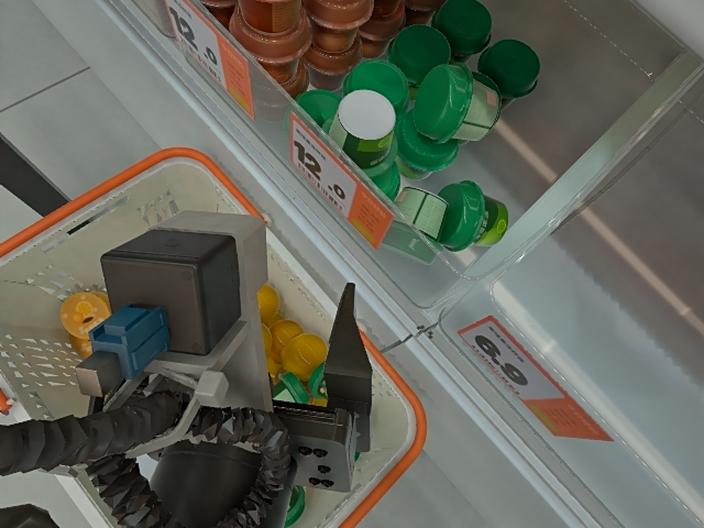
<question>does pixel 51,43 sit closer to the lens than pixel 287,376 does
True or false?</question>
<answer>False</answer>
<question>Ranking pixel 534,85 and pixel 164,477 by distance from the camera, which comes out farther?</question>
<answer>Ranking pixel 534,85 and pixel 164,477 by depth, the farther comes out as pixel 534,85.</answer>
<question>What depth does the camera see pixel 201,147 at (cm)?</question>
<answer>The distance from the camera to pixel 201,147 comes out to 59.1 centimetres.</answer>
